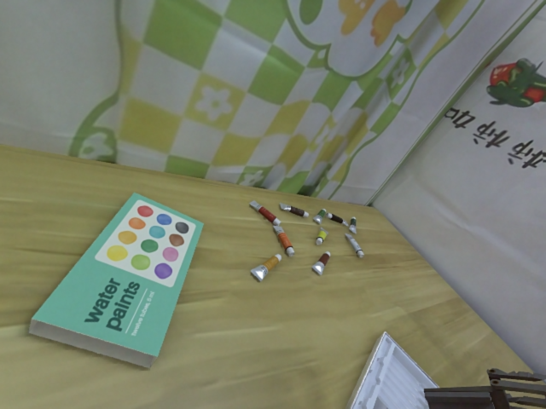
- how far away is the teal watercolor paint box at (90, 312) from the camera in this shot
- 23 centimeters, roughly.
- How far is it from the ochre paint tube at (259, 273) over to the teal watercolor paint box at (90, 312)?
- Estimated: 20 centimeters.
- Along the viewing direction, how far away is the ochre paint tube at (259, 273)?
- Around 39 centimeters.
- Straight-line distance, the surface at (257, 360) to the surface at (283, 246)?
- Estimated: 20 centimeters.
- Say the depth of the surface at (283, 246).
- Roughly 47 centimeters from the viewpoint.
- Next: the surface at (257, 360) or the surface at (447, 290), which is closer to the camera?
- The surface at (257, 360) is nearer the lens.
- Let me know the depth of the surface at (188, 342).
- The depth is 28 centimeters.
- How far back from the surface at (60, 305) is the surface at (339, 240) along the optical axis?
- Close to 38 centimeters.
